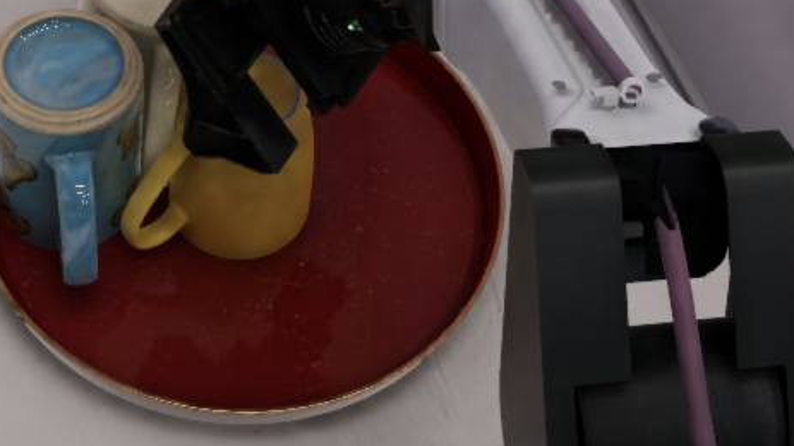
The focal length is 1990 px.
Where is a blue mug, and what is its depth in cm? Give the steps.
Pixel: (74, 74)
Edges: (63, 9), (63, 276)
Size in the image = 276 - 9 = 267 px
Actual size ≈ 14.6 cm
Distance = focal length · actual size / size in the image = 1990 · 14.6 / 267 = 108.8 cm
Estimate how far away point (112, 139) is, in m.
1.05
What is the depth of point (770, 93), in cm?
120.6
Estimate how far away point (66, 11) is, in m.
1.08
